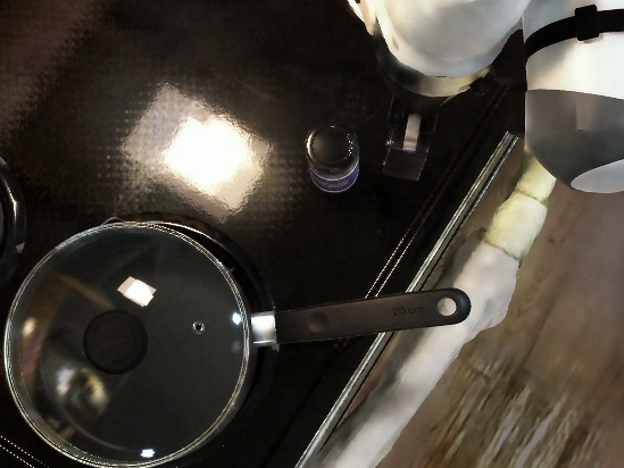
Prompt: In this picture, how far from the camera is the glass lid at (117, 392)? Tell me briefly.
Response: It's roughly 1.028 m from the lens.

Prompt: How wide is the glass lid at (117, 392), so I know how far to open the claw? Tell me briefly.
Response: 0.204 m, roughly.

Prompt: How far is the glass lid at (117, 392) located from the pale yellow cloth at (525, 219)? Tell me briefly.
Response: Straight line: 0.433 m.

